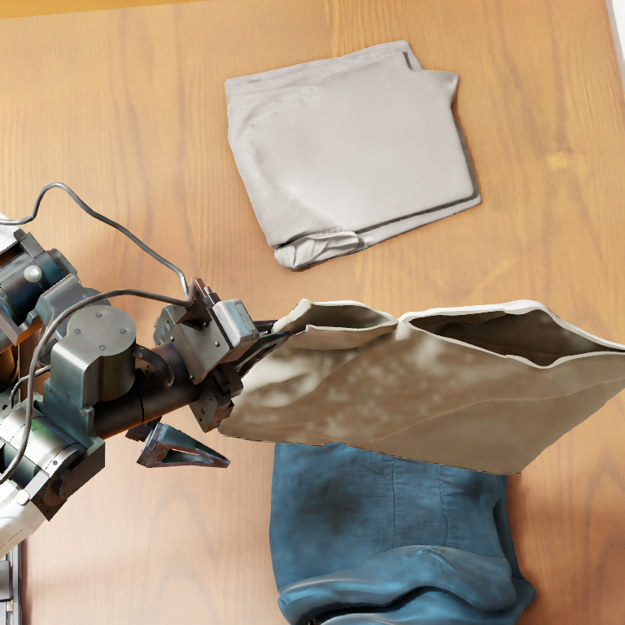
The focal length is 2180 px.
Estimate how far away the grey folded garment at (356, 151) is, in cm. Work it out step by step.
True size ≈ 26.9 cm
Endpoints: (241, 178), (461, 128)
Size in pixels = sqrt((461 - 241)^2 + (178 - 128)^2) = 226 px
Distance = focal length * true size / size in pixels = 2180 * 26.9 / 226 = 259.5 cm
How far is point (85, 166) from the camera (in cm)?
260.3
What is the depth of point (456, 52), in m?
2.685
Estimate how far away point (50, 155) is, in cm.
261.4
